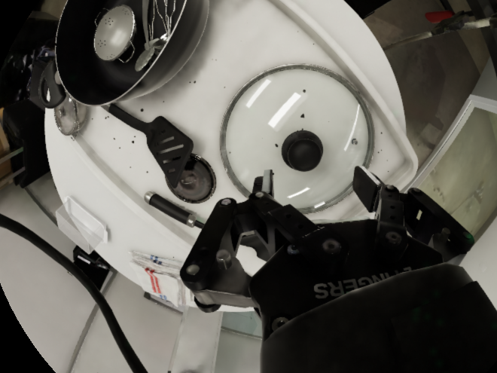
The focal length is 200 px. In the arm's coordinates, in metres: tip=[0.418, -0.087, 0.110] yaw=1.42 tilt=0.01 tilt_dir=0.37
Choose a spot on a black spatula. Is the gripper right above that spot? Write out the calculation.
Black spatula: at (181, 139)
Where the gripper would land: (298, 145)
Error right in the image ≈ -0.165 m
Error up in the image ≈ 0.013 m
Image right, in the arm's axes = (cos(yaw), sin(yaw)) = (cos(1.42), sin(1.42)) = (0.150, 0.989)
Image up, in the arm's axes = (-sin(yaw), cos(yaw)) = (-0.989, 0.150)
Move = error right × image right + error up × image up = -0.165 × (0.150, 0.989) + 0.013 × (-0.989, 0.150) = (-0.038, -0.161) m
New position = tip + move = (0.418, -0.087) + (-0.038, -0.161) = (0.380, -0.248) m
Distance to move = √((-0.038)² + (-0.161)²) = 0.165 m
Lined up (within 0.02 m)? 0.165 ≥ 0.02, so no
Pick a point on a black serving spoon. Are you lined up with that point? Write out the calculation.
Black serving spoon: at (182, 215)
Where the gripper would land: (298, 145)
Error right in the image ≈ -0.203 m
Error up in the image ≈ -0.129 m
Image right, in the arm's axes = (cos(yaw), sin(yaw)) = (cos(1.42), sin(1.42)) = (0.150, 0.989)
Image up, in the arm's axes = (-sin(yaw), cos(yaw)) = (-0.989, 0.150)
Move = error right × image right + error up × image up = -0.203 × (0.150, 0.989) + (-0.129) × (-0.989, 0.150) = (0.097, -0.220) m
New position = tip + move = (0.418, -0.087) + (0.097, -0.220) = (0.515, -0.307) m
Distance to move = √(0.097² + (-0.220)²) = 0.240 m
Lined up (within 0.02 m)? 0.240 ≥ 0.02, so no
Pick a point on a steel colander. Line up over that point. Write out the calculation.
Steel colander: at (121, 39)
Where the gripper would land: (298, 145)
Error right in the image ≈ -0.281 m
Error up in the image ≈ 0.203 m
Image right, in the arm's axes = (cos(yaw), sin(yaw)) = (cos(1.42), sin(1.42)) = (0.150, 0.989)
Image up, in the arm's axes = (-sin(yaw), cos(yaw)) = (-0.989, 0.150)
Move = error right × image right + error up × image up = -0.281 × (0.150, 0.989) + 0.203 × (-0.989, 0.150) = (-0.243, -0.247) m
New position = tip + move = (0.418, -0.087) + (-0.243, -0.247) = (0.175, -0.334) m
Distance to move = √((-0.243)² + (-0.247)²) = 0.346 m
Lined up before the move (within 0.02 m)? 0.346 ≥ 0.02, so no
